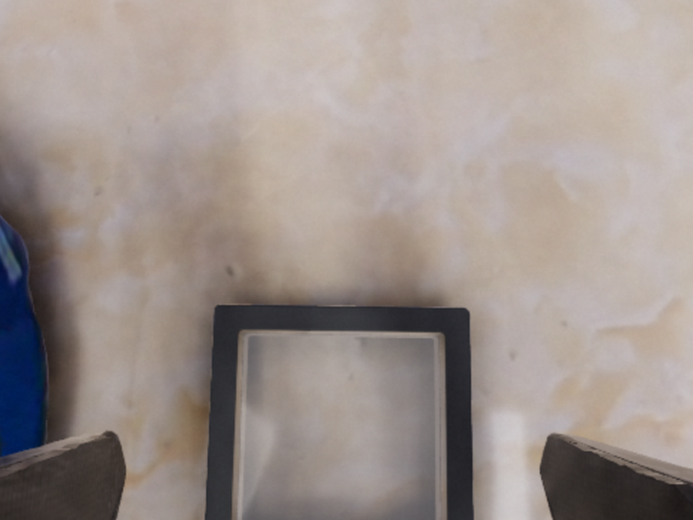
Which one's nearer, pixel <109, 503> or pixel <622, 106>? Answer in a sentence. From the camera's viewpoint, the closer of pixel <109, 503> and pixel <622, 106> is pixel <109, 503>.
What depth would a depth sensor at the camera report for pixel <428, 65>? Answer in a sentence. Measured from the camera, pixel <428, 65> is 22.2 cm away.
What's the camera depth reading for pixel <115, 340>? Answer in a sentence. The distance from the camera to pixel <115, 340> is 20.4 cm.
